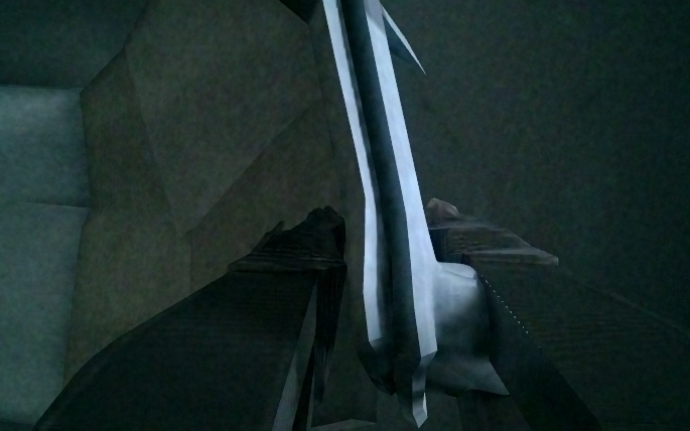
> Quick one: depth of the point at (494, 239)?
Roughly 12.6 cm.
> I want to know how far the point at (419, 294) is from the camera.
The point at (419, 294) sits about 9.2 cm away.
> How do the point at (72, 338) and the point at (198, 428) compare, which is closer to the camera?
The point at (198, 428) sits closer.
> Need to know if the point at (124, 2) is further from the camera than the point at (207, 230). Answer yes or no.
yes
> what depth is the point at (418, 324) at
Roughly 8.9 cm.
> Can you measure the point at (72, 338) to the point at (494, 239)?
Best guess: 22.4 cm.
